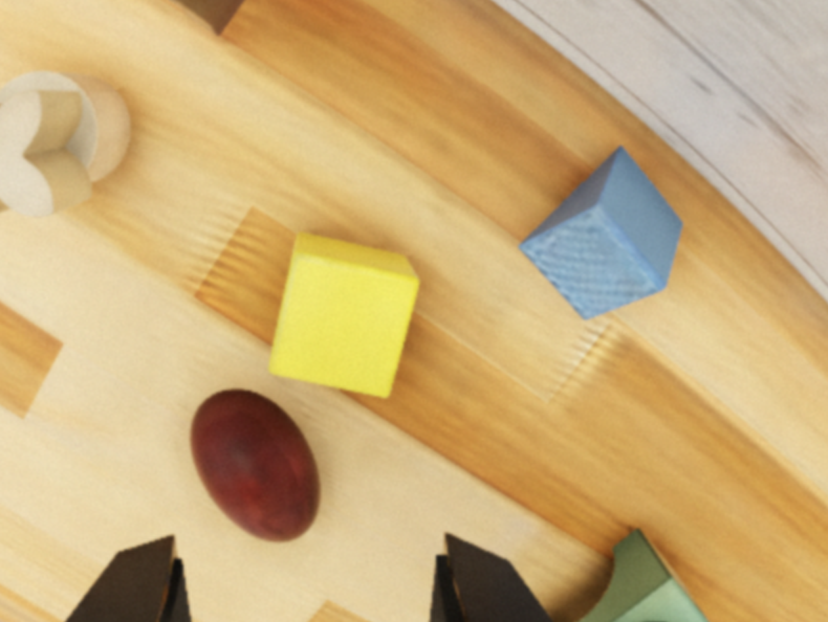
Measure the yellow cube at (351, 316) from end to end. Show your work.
Physical span ≈ 2.9 cm
Edges: (283, 302), (407, 329)
Span in pixels = √((407 - 283)² + (329 - 302)²) = 127 px
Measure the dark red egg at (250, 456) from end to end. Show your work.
Physical span ≈ 4.8 cm
Edges: (213, 394), (299, 537)
Span in pixels = √((299 - 213)² + (537 - 394)²) = 167 px
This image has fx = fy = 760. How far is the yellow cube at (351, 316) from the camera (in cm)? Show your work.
Depth = focal length · physical span / span in pixels = 760 · 2.9 / 127 = 17.4 cm
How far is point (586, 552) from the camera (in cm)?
22.4
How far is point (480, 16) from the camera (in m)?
0.175
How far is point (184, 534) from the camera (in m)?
0.220
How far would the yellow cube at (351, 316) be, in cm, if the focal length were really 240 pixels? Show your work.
Depth = focal length · physical span / span in pixels = 240 · 2.9 / 127 = 5.5 cm
